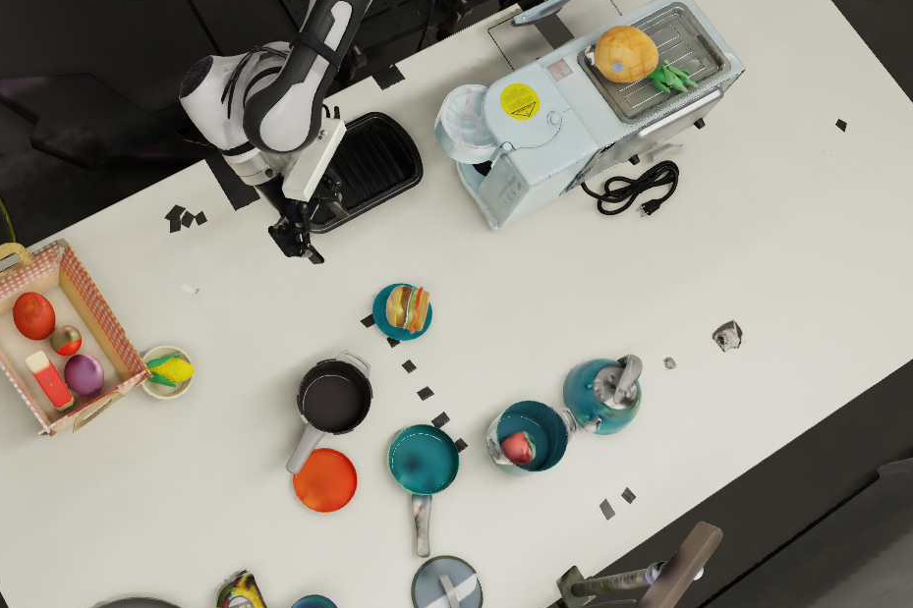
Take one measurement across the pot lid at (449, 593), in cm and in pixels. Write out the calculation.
Actual size ≈ 11.3 cm
Endpoints: (410, 593), (483, 593)
Size in the image = 483 − 410 = 73 px
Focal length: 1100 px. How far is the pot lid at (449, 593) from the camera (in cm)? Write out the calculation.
Distance = focal length × actual size / size in the image = 1100 × 11.3 / 73 = 170.3 cm
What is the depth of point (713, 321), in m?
1.887
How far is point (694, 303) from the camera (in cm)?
189.3
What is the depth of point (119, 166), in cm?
264.9
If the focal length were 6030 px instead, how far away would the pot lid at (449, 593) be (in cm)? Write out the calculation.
Distance = focal length × actual size / size in the image = 6030 × 11.3 / 73 = 933.4 cm
